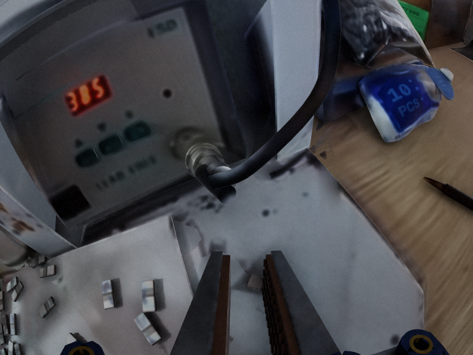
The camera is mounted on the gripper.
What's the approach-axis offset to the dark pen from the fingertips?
Approx. 3.0 centimetres.
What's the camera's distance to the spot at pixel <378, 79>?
Approx. 15.0 centimetres.
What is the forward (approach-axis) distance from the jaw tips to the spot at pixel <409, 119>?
Approx. 7.2 centimetres.
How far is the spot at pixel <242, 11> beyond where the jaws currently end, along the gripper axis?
Approx. 7.6 centimetres.
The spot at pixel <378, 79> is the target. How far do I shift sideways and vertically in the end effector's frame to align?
11.0 centimetres to the right / 10.8 centimetres up.
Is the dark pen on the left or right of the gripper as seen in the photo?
Right.
